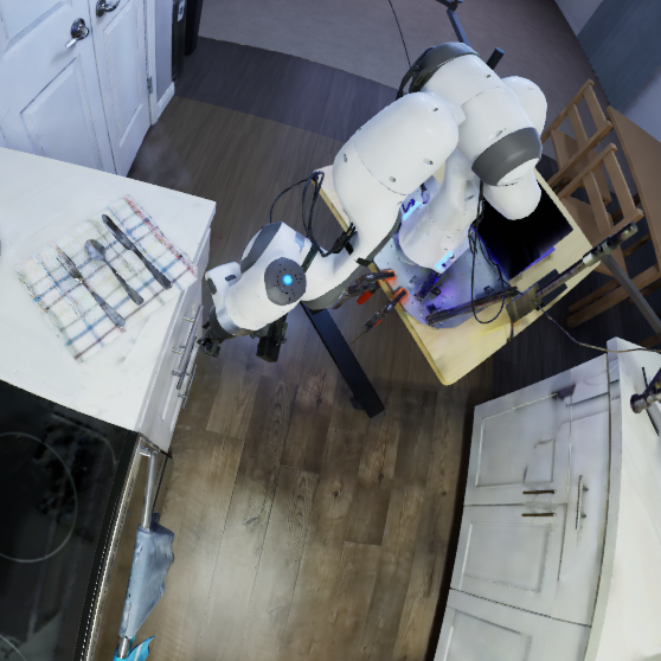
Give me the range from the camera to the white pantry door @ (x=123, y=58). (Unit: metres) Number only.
1.29

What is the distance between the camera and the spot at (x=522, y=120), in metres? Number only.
0.46

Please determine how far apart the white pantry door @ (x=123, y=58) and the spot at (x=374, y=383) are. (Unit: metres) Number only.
1.67

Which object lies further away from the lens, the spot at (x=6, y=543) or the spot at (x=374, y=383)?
spot at (x=374, y=383)

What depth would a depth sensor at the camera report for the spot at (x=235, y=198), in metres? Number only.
1.93

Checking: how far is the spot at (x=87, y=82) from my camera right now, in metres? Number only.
1.10

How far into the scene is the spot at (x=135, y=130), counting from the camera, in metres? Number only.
1.72

